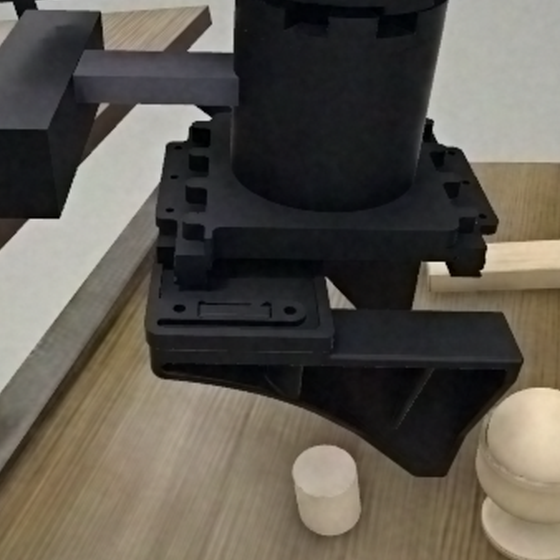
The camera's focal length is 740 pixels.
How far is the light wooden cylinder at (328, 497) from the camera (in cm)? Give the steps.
Actual span ≈ 4.0 cm
Endpoints: (320, 445), (334, 534)
Span in pixels = sqrt((334 - 320)^2 + (534 - 445)^2) = 90 px
Distance = focal length * actual span / span in pixels = 740 * 4.0 / 90 = 32.9 cm
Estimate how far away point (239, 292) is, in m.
0.21
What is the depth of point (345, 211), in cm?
20.8
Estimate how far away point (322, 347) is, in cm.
19.3
